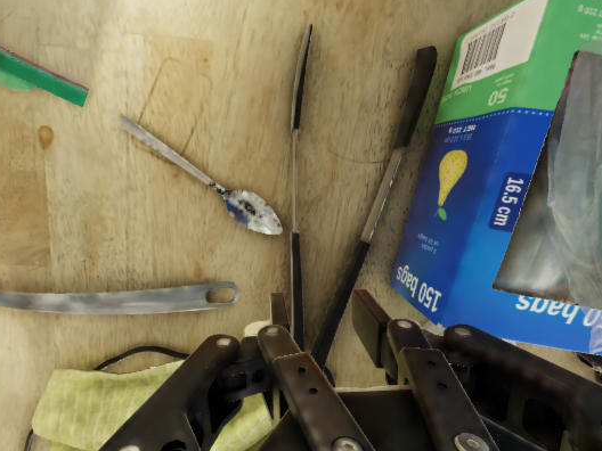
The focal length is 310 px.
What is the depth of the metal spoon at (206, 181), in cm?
23.8
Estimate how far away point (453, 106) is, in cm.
22.1
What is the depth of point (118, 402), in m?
0.260
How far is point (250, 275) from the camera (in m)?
0.266
